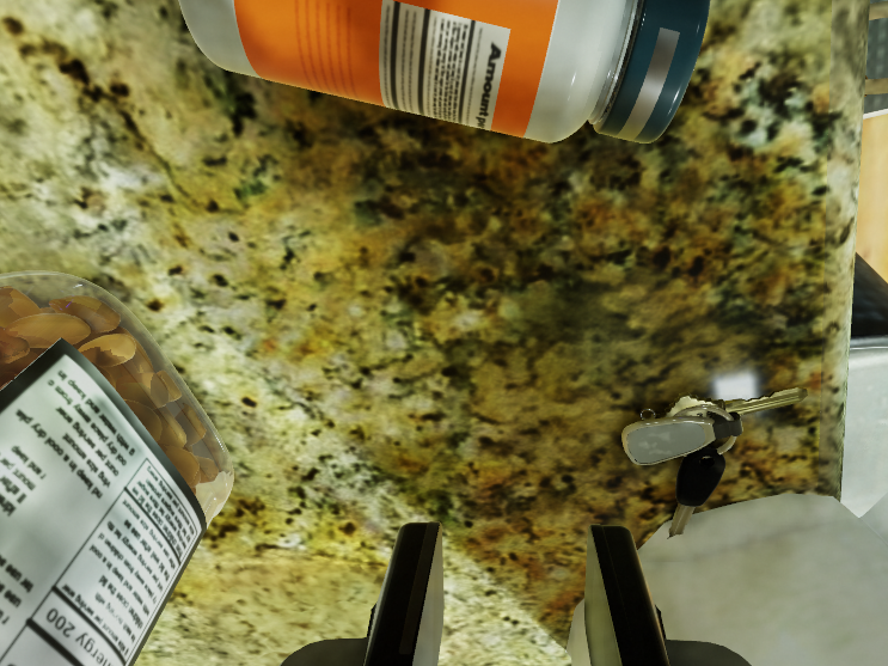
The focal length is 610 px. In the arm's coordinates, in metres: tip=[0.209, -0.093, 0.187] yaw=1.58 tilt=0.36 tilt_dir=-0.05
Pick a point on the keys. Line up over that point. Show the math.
Keys: at (702, 414)
Going straight down, the gripper lands at: (520, 281)
Gap right in the image ≈ 0.070 m
Gap up in the image ≈ -0.055 m
Image right, in the arm's axes = (cos(yaw), sin(yaw)) = (cos(1.58), sin(1.58)) = (-0.009, 1.000)
Image up, in the arm's axes = (-sin(yaw), cos(yaw)) = (-1.000, -0.009)
Move = gap right · image right + gap up · image up = 0.070 · (-0.009, 1.000) + (-0.055) · (-1.000, -0.009) = (0.054, 0.070) m
New position = tip + move = (0.209, -0.093) + (0.054, 0.070) = (0.263, -0.023) m
Distance to move = √(0.054² + 0.070²) = 0.088 m
Lined up already (within 0.02 m)? 0.088 ≥ 0.02, so no
